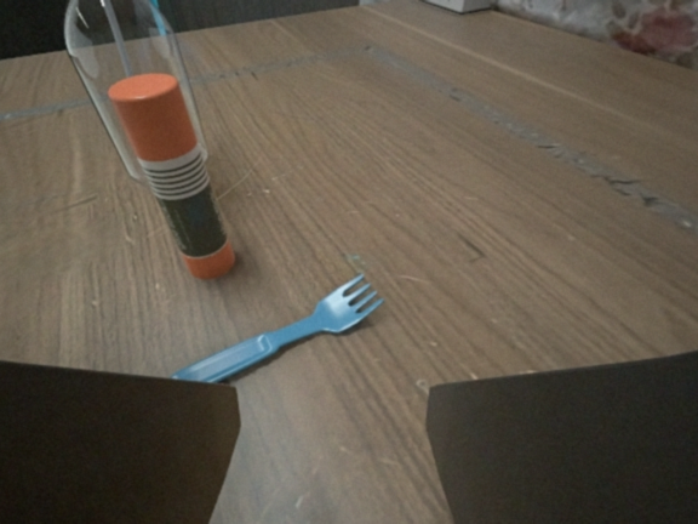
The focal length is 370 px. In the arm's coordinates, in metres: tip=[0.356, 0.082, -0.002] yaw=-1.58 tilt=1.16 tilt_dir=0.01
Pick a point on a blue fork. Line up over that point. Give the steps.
Blue fork: pixel (236, 357)
Going straight down, the gripper lands at: (340, 490)
Gap right in the picture ≈ -0.047 m
Gap up in the picture ≈ 0.053 m
Picture right, in the arm's axes = (cos(yaw), sin(yaw)) = (cos(-1.58), sin(-1.58)) = (-0.009, -1.000)
Picture up, in the arm's axes = (-sin(yaw), cos(yaw)) = (1.000, -0.009)
Move = gap right × picture right + gap up × picture up = -0.047 × (-0.009, -1.000) + 0.053 × (1.000, -0.009) = (0.053, 0.047) m
Goal = tip + move = (0.356, 0.082) + (0.053, 0.047) = (0.409, 0.129) m
Length of the move = √(0.053² + 0.047²) = 0.071 m
Already lined up (within 0.02 m)? 0.071 ≥ 0.02, so no
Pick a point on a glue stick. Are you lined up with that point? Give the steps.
Glue stick: pixel (188, 223)
Going straight down, the gripper lands at: (340, 490)
Gap right in the picture ≈ -0.073 m
Gap up in the picture ≈ 0.105 m
Picture right, in the arm's axes = (cos(yaw), sin(yaw)) = (cos(-1.58), sin(-1.58)) = (-0.009, -1.000)
Picture up, in the arm's axes = (-sin(yaw), cos(yaw)) = (1.000, -0.009)
Move = gap right × picture right + gap up × picture up = -0.073 × (-0.009, -1.000) + 0.105 × (1.000, -0.009) = (0.106, 0.072) m
Goal = tip + move = (0.356, 0.082) + (0.106, 0.072) = (0.462, 0.154) m
Length of the move = √(0.106² + 0.072²) = 0.128 m
Lined up (within 0.02 m)? 0.128 ≥ 0.02, so no
